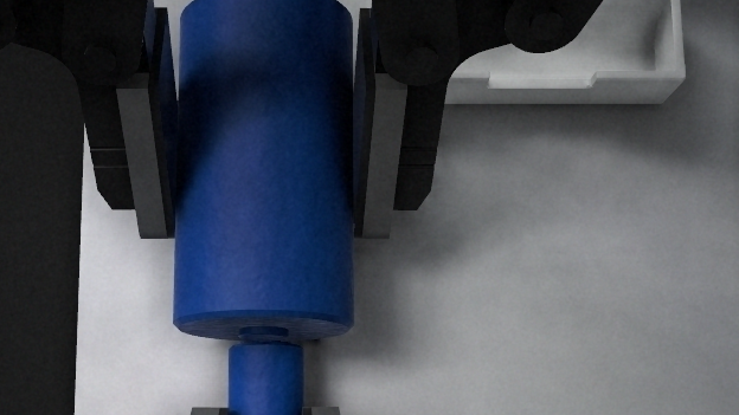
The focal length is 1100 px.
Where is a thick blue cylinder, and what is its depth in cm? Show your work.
Position in the image: (256, 117)
Edges: (176, 161), (352, 161)
Size in pixels = 352 - 176 = 176 px
Real size ~ 3.2 cm
Depth = focal length * real size / size in pixels = 1100 * 3.2 / 176 = 20.0 cm
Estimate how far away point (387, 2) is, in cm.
16.1
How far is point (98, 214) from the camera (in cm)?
22.0
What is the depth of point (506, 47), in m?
0.223
